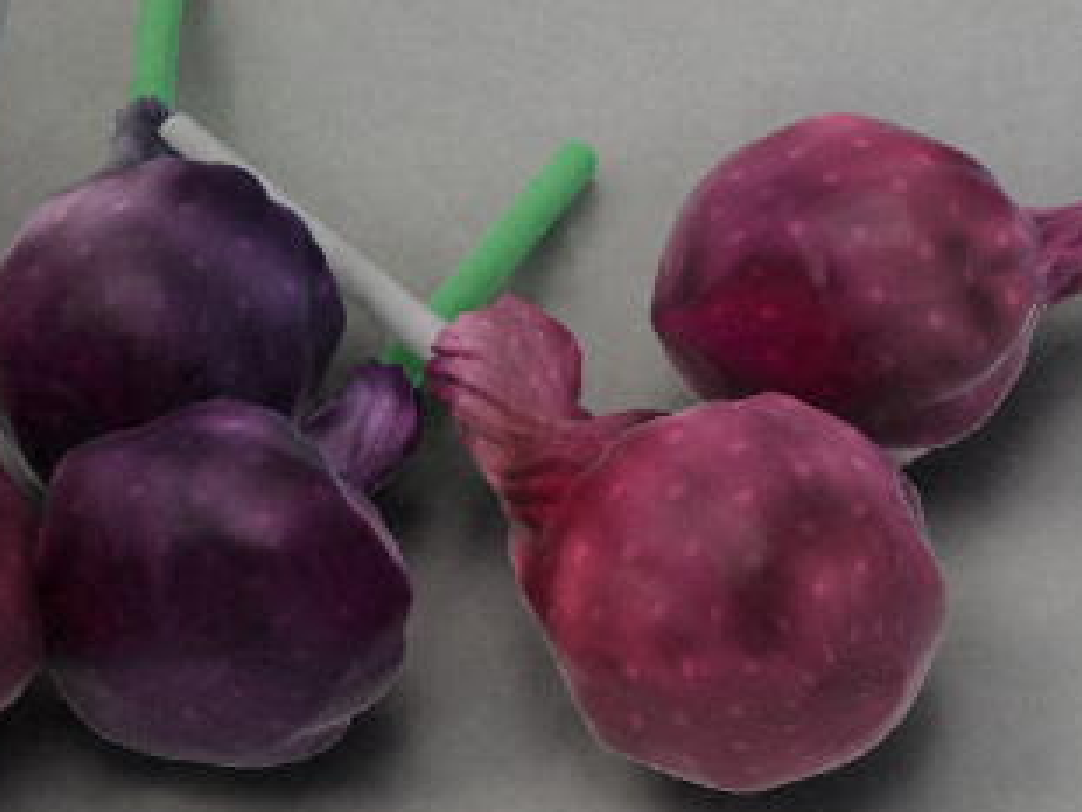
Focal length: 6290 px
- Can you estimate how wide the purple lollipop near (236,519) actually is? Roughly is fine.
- about 1 inch
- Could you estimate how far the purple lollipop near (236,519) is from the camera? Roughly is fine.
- about 16 inches
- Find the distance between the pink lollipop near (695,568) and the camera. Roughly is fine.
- about 16 inches
